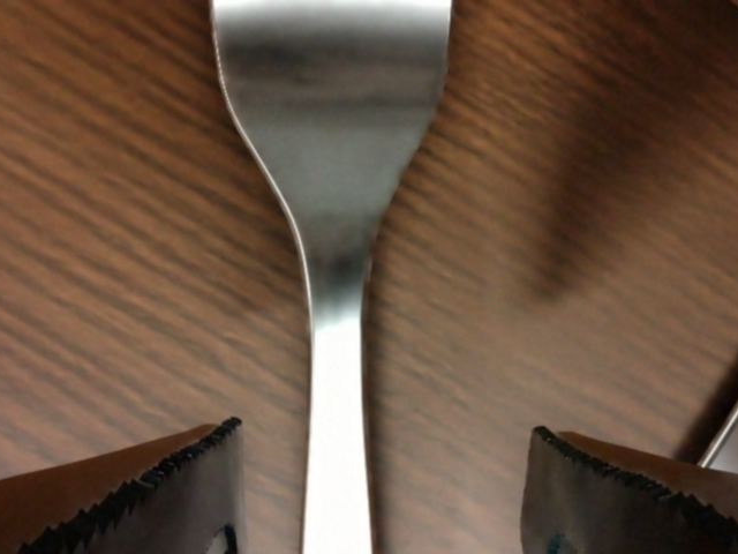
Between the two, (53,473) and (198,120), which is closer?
(53,473)

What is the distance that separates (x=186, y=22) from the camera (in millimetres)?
109

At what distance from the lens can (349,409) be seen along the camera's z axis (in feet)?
0.366

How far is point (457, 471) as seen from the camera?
0.416ft

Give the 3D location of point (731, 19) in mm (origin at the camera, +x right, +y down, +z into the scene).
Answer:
(41, -29, 111)

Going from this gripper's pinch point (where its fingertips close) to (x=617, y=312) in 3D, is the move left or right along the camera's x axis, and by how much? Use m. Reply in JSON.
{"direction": "right", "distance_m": 0.029}

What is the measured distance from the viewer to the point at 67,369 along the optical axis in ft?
0.397

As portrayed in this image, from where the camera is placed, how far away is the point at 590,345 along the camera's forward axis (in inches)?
4.81

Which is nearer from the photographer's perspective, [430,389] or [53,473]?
[53,473]

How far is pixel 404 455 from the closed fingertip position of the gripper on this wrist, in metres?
0.023

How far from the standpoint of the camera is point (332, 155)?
108mm

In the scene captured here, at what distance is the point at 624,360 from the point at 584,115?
0.104 ft

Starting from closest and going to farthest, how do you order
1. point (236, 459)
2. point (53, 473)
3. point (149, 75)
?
point (53, 473) → point (236, 459) → point (149, 75)

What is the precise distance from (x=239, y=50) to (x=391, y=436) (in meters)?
0.052

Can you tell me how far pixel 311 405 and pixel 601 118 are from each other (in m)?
0.047

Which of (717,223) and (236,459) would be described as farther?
(717,223)

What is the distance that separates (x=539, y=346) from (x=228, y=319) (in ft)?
0.128

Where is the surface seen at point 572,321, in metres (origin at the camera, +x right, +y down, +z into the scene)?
(0.025, 0.006, 0.121)

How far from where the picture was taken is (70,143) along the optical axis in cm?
11.3

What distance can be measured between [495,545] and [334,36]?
70 mm

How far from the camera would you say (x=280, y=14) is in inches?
4.18

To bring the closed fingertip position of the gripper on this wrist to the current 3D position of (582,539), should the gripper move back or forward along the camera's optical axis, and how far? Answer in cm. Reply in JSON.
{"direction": "back", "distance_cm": 2.6}

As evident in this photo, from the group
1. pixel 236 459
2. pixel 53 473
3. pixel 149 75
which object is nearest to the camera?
pixel 53 473

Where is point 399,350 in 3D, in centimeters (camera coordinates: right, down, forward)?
(0.4, 0.9, 12.2)

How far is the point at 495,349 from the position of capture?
0.122m

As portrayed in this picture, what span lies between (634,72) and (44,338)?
0.078 meters

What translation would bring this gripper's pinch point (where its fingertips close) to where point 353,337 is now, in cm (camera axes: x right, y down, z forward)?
(-0.4, -1.6, 0.5)
